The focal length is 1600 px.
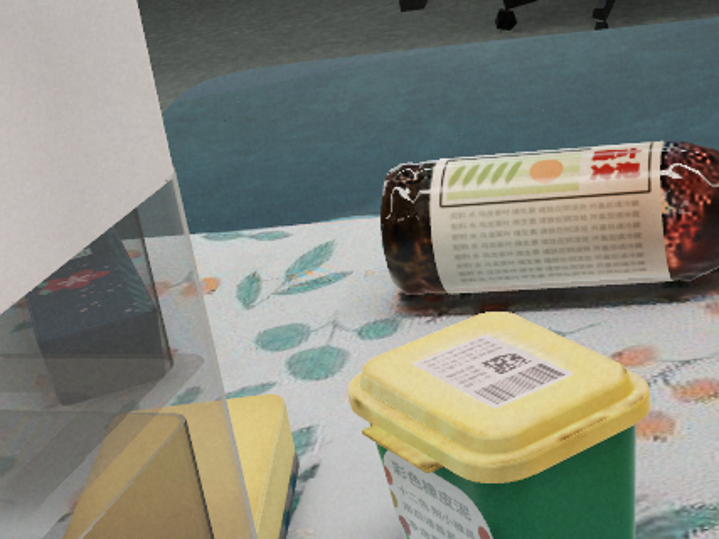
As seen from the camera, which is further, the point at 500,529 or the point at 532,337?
the point at 532,337

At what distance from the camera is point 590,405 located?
49.6 cm

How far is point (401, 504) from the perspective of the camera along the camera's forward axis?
0.549 meters

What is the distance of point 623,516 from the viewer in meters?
0.519

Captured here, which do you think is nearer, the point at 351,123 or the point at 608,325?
the point at 608,325

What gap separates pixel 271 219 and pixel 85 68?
55.9 cm

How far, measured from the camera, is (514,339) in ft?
1.779

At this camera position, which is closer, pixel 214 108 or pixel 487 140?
pixel 487 140

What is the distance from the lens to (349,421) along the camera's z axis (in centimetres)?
67.0

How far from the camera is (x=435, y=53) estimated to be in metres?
1.211

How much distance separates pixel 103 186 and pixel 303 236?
51.6 cm

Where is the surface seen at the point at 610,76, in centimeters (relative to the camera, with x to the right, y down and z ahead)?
(16.8, -12.9, 107.5)

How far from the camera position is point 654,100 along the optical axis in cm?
101.1

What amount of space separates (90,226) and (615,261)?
15.75 inches

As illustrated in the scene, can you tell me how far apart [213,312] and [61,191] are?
454mm

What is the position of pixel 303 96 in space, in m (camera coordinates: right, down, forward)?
(-0.040, -0.125, 1.159)

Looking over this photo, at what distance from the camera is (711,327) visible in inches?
27.35
